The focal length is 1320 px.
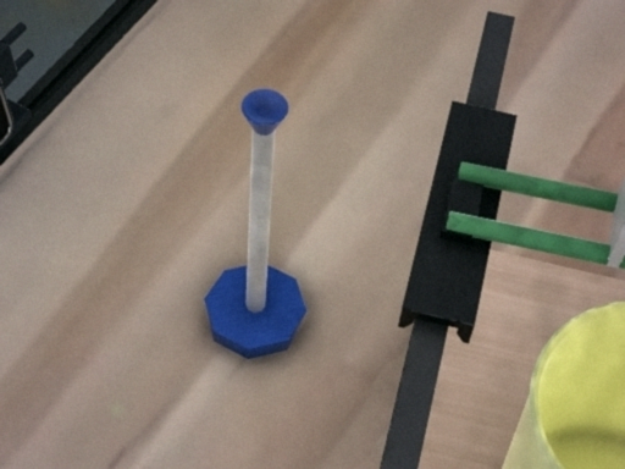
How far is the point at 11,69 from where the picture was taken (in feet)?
2.098

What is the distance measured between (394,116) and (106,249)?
0.163 metres

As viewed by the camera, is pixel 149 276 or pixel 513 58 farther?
pixel 513 58

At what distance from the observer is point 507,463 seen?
1.559 ft

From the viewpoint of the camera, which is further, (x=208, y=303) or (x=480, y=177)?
(x=208, y=303)

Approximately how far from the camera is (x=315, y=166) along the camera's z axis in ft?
2.128

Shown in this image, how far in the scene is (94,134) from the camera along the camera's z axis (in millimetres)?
651

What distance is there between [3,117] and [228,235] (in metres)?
0.122

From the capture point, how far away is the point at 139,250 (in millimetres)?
614

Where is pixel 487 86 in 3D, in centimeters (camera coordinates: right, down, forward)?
(5.9, -5.0, 44.7)

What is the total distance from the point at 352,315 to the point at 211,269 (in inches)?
2.70

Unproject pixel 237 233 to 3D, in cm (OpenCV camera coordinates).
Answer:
(-3.5, 0.0, 62.3)

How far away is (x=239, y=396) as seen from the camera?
0.574 metres

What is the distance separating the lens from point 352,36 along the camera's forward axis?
0.700m

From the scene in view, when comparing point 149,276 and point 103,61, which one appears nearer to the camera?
point 149,276

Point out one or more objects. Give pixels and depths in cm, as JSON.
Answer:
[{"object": "blue disc-ended rod", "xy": [247, 327], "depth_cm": 58.3}]

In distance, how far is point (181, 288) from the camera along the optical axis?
0.603m
